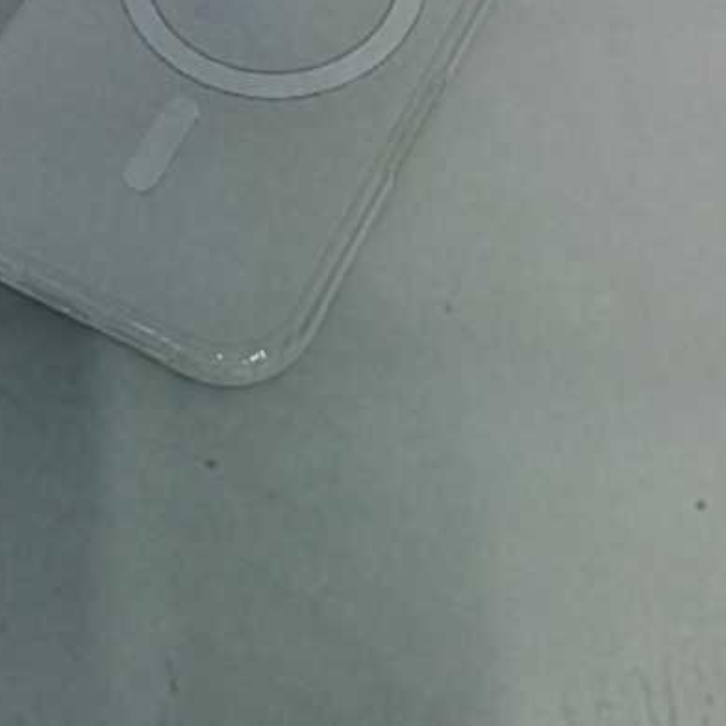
distance the spot at (662, 460) and the spot at (691, 606)
Answer in millimeters.

24 millimetres

what is distance of the clear phone case at (163, 52) to the camera
Answer in millimeters.

182 millimetres

Please estimate how far the spot at (247, 521) lies from the clear phone case at (163, 52). Answer in millimeters.

83 millimetres

Let me know the depth of the spot at (662, 460). Answer in millimeters.

171 millimetres

depth of the spot at (395, 617)
Answer in millimeters.

157 millimetres

What's the z-distance of the spot at (80, 473) from the camera? Answer in millimeters.

158 millimetres

